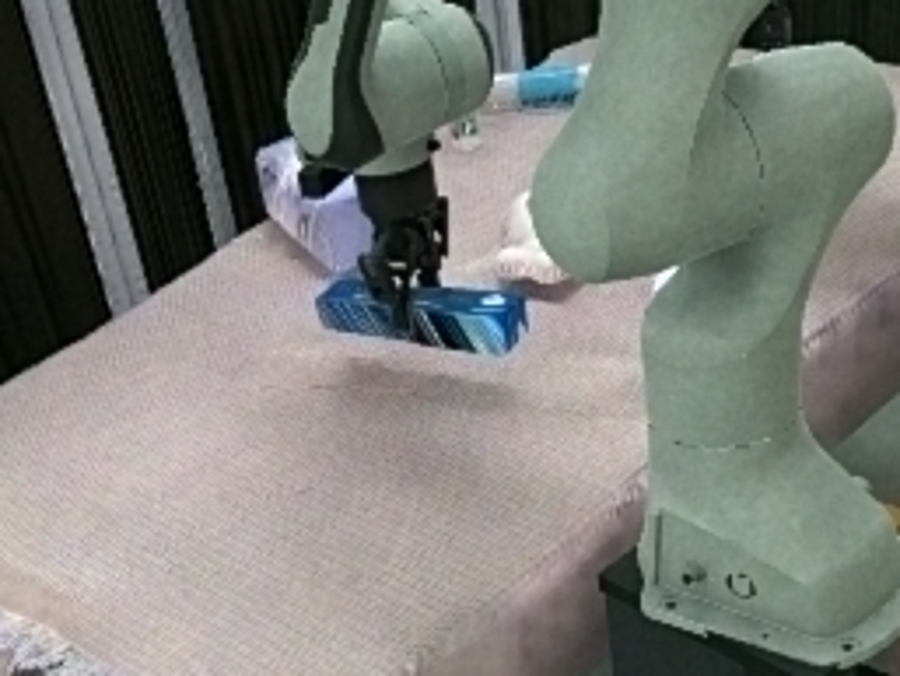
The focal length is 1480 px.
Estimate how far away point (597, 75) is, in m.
0.936
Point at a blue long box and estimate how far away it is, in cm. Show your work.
Location: (457, 316)
Edge pixels: (315, 306), (528, 326)
Apparent size = √((528 − 315)² + (326 − 306)²) = 214 px
Real size ≈ 21.9 cm
Depth = focal length × real size / apparent size = 1480 × 21.9 / 214 = 151.5 cm
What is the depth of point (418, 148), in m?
1.332
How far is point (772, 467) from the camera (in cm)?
106.5
